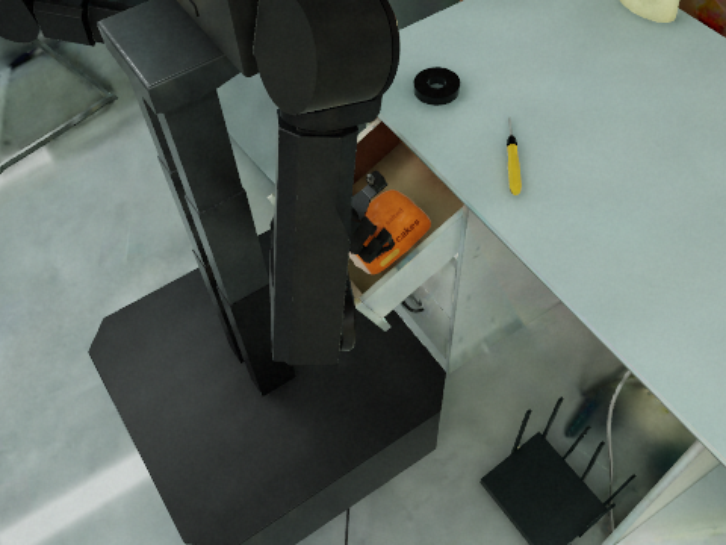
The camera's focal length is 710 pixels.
Along the camera's viewing axis, the yellow handled screwdriver seen at (x=515, y=189) is 1.11 metres out.
The estimated depth of the black flat box seen at (x=524, y=497) from the camera is 1.54 metres.
The distance from the camera to the black ring seen at (x=451, y=84) comes out to 1.24 metres.
In camera coordinates, the spot at pixel (x=244, y=149) has a depth of 2.15 metres.
Looking through the camera, the spot at pixel (x=660, y=279) is about 1.02 metres away.
Of the spot at pixel (x=531, y=211) and the spot at pixel (x=398, y=342), the shallower in depth is the spot at pixel (x=531, y=211).
